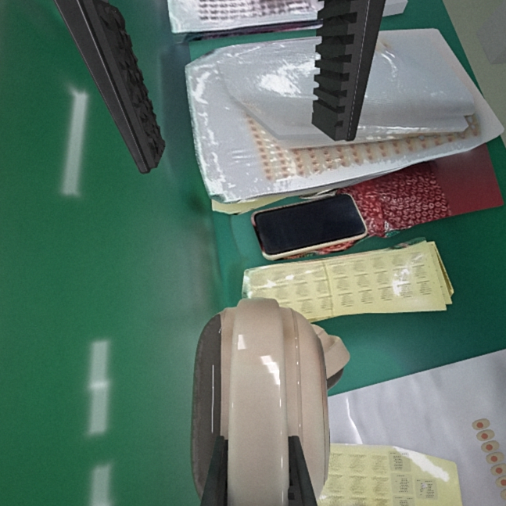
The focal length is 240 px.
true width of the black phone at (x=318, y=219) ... 81 millimetres
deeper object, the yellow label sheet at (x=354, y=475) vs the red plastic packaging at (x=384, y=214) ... the red plastic packaging
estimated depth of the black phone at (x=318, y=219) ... 377 millimetres
